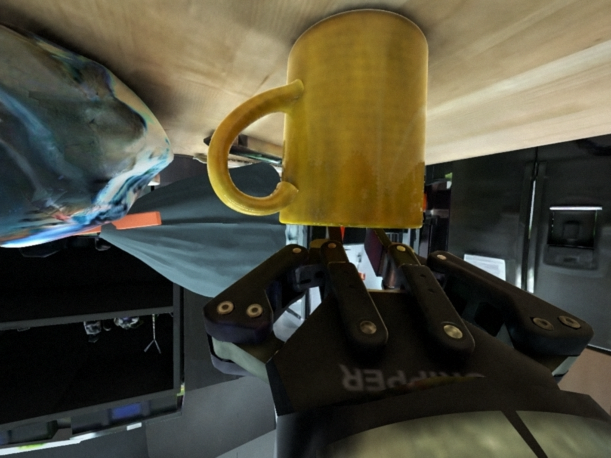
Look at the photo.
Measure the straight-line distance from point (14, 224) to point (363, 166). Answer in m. 0.189 metres
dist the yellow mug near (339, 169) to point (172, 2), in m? 0.110 metres
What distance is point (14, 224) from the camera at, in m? 0.130 metres
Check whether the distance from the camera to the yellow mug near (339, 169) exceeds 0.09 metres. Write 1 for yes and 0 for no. 1
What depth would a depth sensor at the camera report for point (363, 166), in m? 0.109 metres
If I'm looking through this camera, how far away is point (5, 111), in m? 0.112 metres
